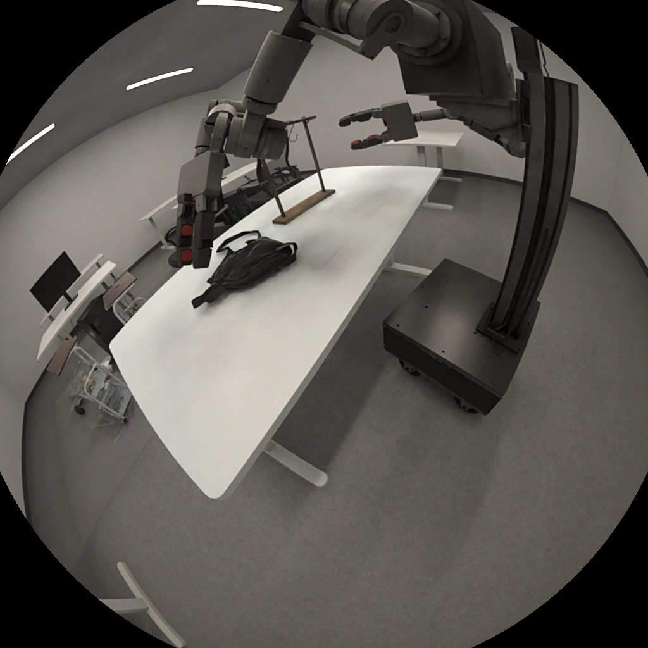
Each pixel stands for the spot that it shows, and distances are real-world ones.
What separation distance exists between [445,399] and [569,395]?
29.62 inches

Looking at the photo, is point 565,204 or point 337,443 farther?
point 337,443

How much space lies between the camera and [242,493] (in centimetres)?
93.4

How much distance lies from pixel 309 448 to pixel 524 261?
43.83 inches

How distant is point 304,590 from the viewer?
574 mm

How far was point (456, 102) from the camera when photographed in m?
0.344

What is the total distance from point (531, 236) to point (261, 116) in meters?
0.677

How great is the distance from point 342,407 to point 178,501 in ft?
3.495

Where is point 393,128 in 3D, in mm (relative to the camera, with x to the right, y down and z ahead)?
(282, -795, 750)

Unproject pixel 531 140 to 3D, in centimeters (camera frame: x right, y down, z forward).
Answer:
(43.9, -38.8, 27.6)

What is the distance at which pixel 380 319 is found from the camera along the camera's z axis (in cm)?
146.1

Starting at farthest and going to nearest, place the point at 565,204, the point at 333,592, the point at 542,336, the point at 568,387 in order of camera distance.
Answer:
the point at 542,336 → the point at 568,387 → the point at 333,592 → the point at 565,204

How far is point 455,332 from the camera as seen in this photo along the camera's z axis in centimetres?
79.1

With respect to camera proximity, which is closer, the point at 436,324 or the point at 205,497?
the point at 436,324

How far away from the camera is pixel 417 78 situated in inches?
11.87

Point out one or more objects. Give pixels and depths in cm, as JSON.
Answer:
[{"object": "wooden stand", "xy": [317, 196], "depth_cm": 99.5}, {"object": "black backpack", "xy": [252, 264], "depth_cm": 63.7}, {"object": "trolley", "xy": [99, 379], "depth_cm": 116.9}]

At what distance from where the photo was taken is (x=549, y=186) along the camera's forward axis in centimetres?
33.3

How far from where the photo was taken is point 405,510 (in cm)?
75.4
